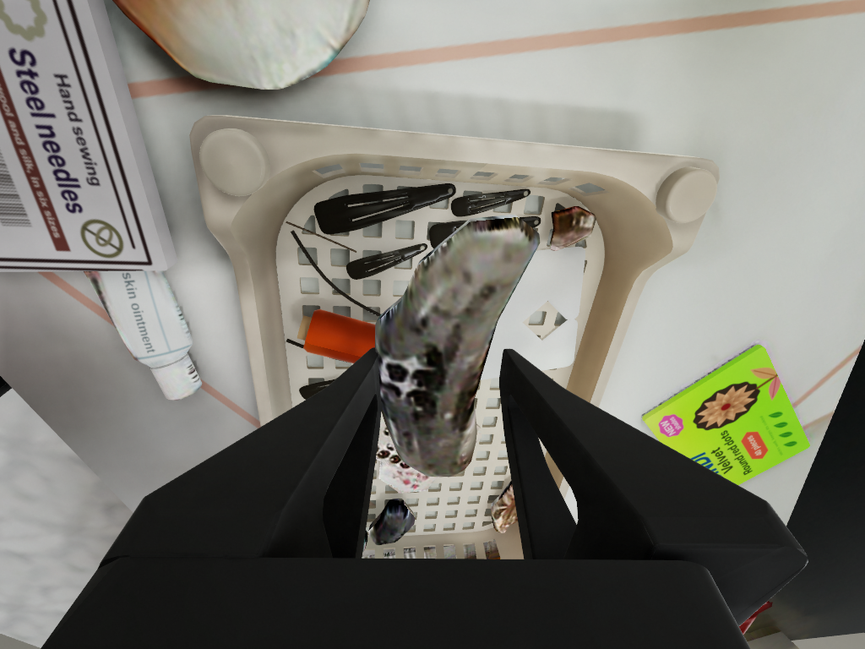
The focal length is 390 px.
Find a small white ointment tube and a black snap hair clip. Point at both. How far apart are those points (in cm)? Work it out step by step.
Small white ointment tube: pixel (150, 327), depth ≈ 17.2 cm
Black snap hair clip: pixel (459, 206), depth ≈ 16.8 cm
Gap in the image plane ≈ 14.4 cm
Depth gap = 17.2 - 16.8 = 0.4 cm
Distance = sqrt(gap in the image plane^2 + depth gap^2) = sqrt(14.4^2 + 0.4^2) = 14.4 cm
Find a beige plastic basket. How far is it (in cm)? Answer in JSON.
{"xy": [668, 193], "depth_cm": 13.5}
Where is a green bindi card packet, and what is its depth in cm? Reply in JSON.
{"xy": [743, 421], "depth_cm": 25.8}
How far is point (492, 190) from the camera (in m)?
0.168
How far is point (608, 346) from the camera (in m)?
0.196
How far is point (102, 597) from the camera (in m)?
0.040
